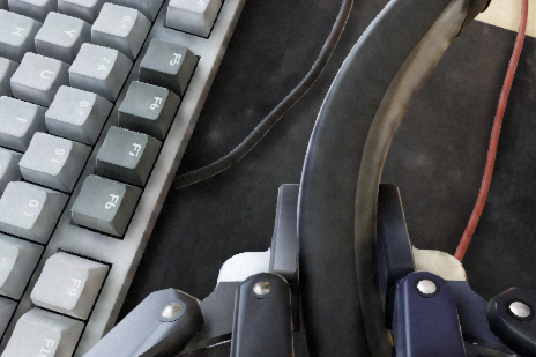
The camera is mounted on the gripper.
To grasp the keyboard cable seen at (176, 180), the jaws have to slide left.
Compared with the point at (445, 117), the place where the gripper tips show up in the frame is lower.
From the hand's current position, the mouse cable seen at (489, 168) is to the right.
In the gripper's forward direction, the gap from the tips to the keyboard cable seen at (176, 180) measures 1.5 inches.
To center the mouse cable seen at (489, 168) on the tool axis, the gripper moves 2.9 inches right and 1.2 inches down.
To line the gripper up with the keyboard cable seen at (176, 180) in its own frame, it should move 2.4 inches left and 0.6 inches down.
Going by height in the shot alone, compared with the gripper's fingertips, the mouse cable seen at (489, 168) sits higher.
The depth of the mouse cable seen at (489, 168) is 8.9 inches.
